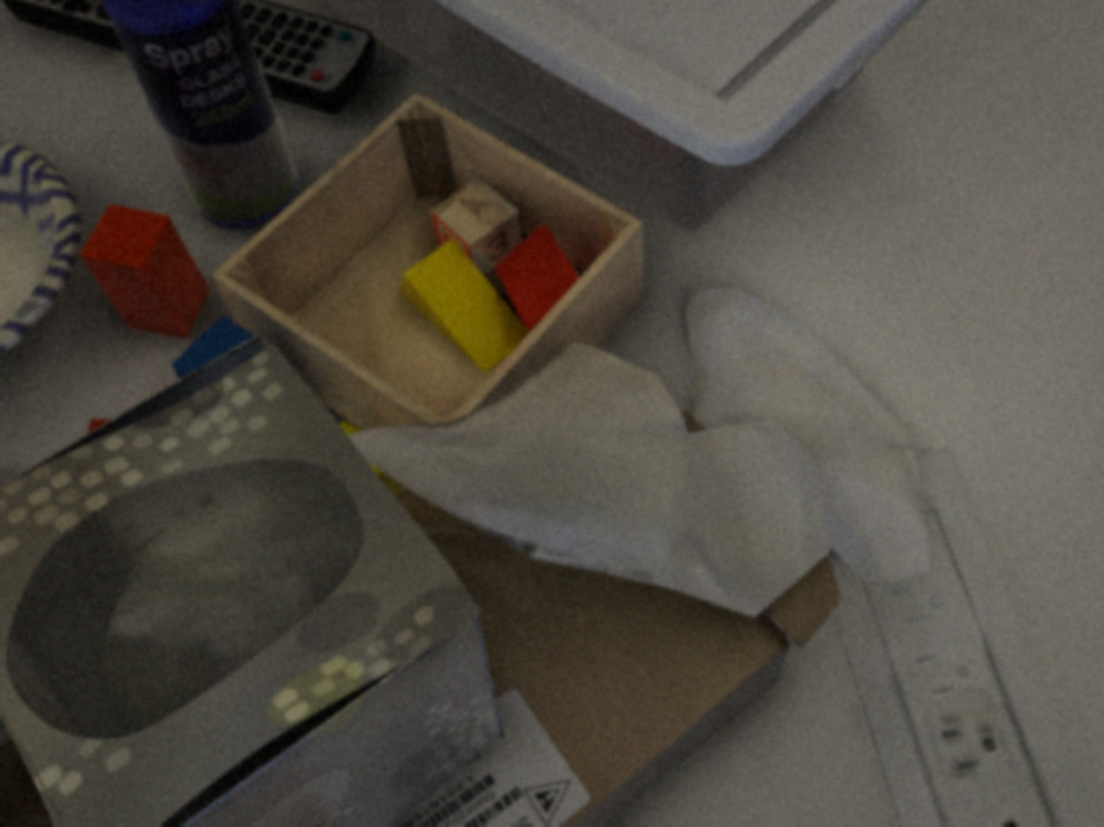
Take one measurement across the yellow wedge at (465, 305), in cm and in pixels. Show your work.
True span ≈ 3.2 cm
Edges: (438, 328), (491, 285)
Span in the image = sqrt((491 - 438)^2 + (328 - 285)^2) = 68 px
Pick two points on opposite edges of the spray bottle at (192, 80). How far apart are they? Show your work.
True span ≈ 5.1 cm
Edges: (147, 101), (255, 53)
Span in the image = sqrt((255 - 147)^2 + (101 - 53)^2) = 118 px
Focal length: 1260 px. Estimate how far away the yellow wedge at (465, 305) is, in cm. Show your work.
Depth = focal length * true span / span in the image = 1260 * 3.2 / 68 = 59.3 cm
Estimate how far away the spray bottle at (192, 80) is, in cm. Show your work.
Depth = focal length * true span / span in the image = 1260 * 5.1 / 118 = 54.5 cm
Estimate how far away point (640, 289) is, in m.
0.594
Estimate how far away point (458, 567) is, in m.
0.470
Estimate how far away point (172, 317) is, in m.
0.569
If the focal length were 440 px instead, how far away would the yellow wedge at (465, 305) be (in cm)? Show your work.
Depth = focal length * true span / span in the image = 440 * 3.2 / 68 = 20.7 cm
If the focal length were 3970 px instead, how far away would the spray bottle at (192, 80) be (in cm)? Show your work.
Depth = focal length * true span / span in the image = 3970 * 5.1 / 118 = 171.6 cm
